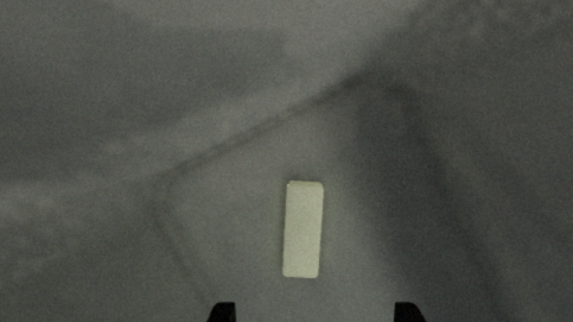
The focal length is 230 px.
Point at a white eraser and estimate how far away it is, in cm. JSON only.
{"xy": [310, 195], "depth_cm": 18.0}
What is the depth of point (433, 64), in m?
0.134
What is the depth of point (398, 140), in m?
0.188
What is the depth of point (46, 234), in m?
0.114
